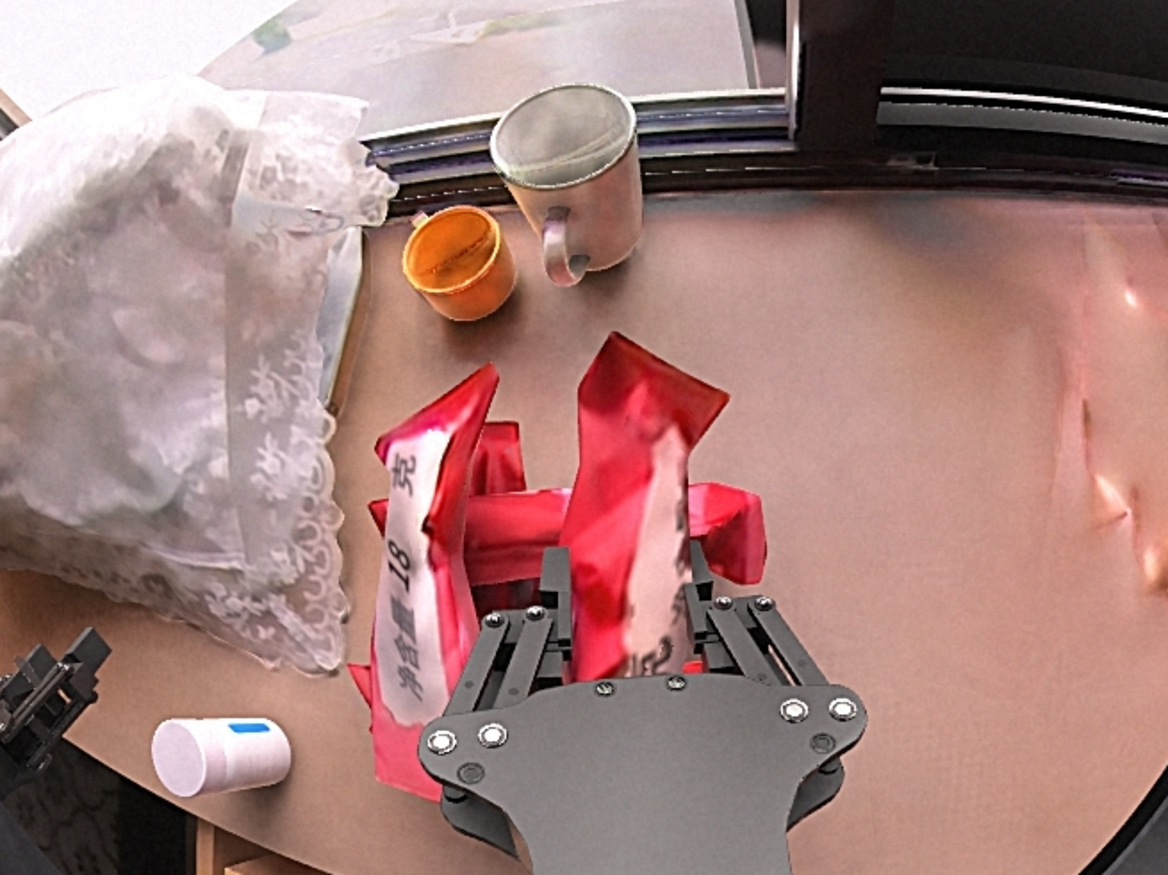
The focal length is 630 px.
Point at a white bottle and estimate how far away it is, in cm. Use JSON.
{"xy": [252, 751], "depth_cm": 28.7}
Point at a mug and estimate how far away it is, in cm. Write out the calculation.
Location: (557, 175)
Opposite edges: (539, 91), (623, 258)
Size in pixels = sqrt((623 - 539)**2 + (258 - 91)**2) = 187 px
Actual size ~ 11.9 cm
Distance from the camera = focal length * actual size / size in pixels = 630 * 11.9 / 187 = 40.1 cm
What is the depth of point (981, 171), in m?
0.380
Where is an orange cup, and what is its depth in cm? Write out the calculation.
Location: (459, 264)
Opposite edges: (459, 205), (459, 320)
Size in pixels = 320 - 205 = 115 px
Actual size ~ 7.8 cm
Distance from the camera = focal length * actual size / size in pixels = 630 * 7.8 / 115 = 42.7 cm
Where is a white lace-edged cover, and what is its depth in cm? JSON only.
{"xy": [106, 378], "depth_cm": 31.8}
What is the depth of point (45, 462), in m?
0.310
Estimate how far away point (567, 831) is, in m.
0.088
